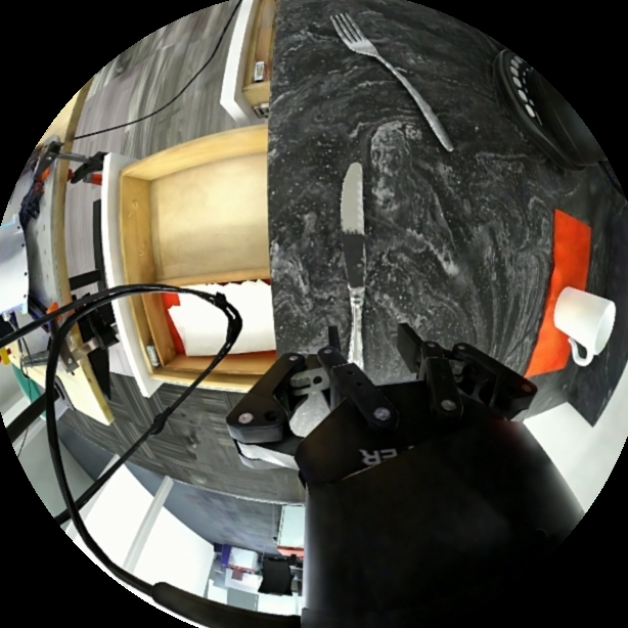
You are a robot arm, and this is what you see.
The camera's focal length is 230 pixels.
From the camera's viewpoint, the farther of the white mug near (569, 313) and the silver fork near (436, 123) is the white mug.
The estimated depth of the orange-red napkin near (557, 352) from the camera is 21.0 centimetres.
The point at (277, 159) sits 16.7 centimetres from the camera.
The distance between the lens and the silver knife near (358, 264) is 18.9 centimetres.
